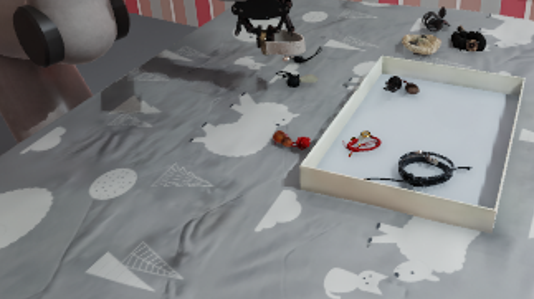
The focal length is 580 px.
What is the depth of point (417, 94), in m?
0.932
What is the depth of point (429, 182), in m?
0.720
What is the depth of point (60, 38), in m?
0.906
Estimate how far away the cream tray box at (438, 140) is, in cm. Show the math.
Actual size: about 24.6 cm
Endpoints: (335, 118), (509, 156)
Size in the image = sqrt((509 - 335)^2 + (156 - 118)^2) = 178 px
Depth = focal length * actual size / size in the image = 580 * 24.6 / 178 = 80.2 cm
